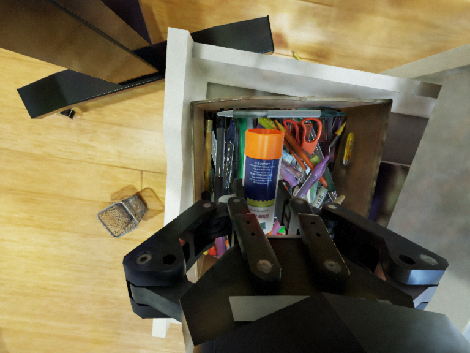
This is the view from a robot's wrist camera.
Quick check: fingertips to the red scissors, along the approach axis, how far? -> 9.1 centimeters
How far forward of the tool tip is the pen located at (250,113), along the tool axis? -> 7.5 centimeters
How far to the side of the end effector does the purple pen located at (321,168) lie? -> right 9.1 centimeters
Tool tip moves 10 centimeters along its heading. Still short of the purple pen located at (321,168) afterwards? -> no
